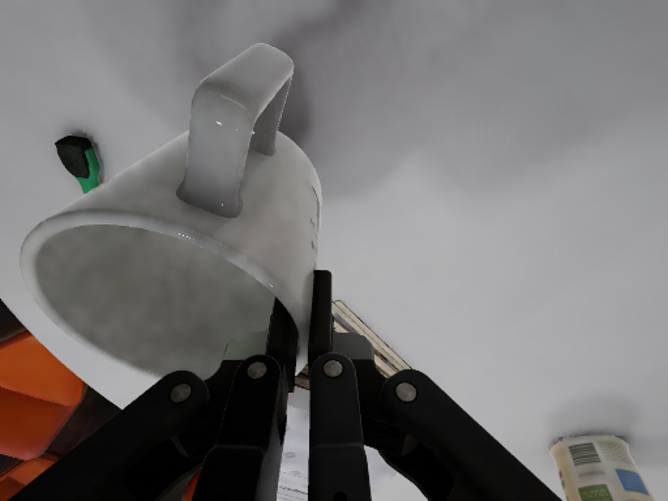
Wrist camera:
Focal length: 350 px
Depth comparison between pixel (354,140) and the stir stick at (384,345): which is farther?
=> The stir stick at (384,345)
What's the z-distance of the white mug at (234,221) from the camera? Round it.
=> 10 cm
Tell me the distance from the camera to pixel (608,347). Round it.
=> 29 cm
Check whether the distance from the camera to pixel (272,238) exceeds 5.6 cm. True or false?
=> True
distance camera pixel (581,471)
Round it.
=> 35 cm
Measure the straight-line distance from the white mug at (234,221) to the stir stick at (384,345). Round it.
=> 25 cm
Given pixel (265,441) and pixel (590,163), return the one closer to the camera.
=> Pixel (265,441)
